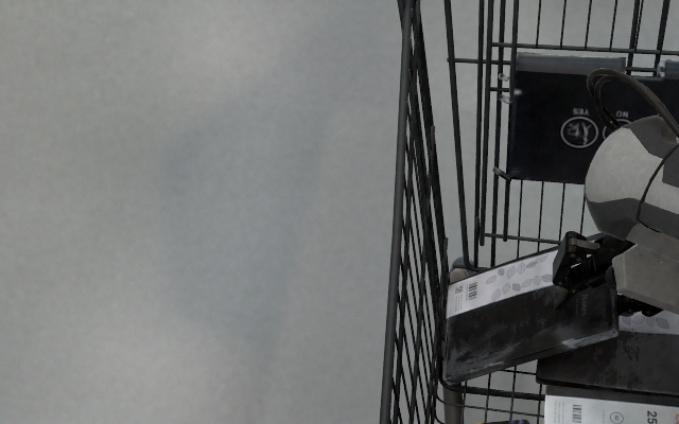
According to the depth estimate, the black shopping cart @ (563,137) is 101.7 cm from the camera.
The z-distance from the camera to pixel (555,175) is 104.7 cm.
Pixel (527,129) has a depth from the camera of 102.4 cm.
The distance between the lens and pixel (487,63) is 99.0 cm.
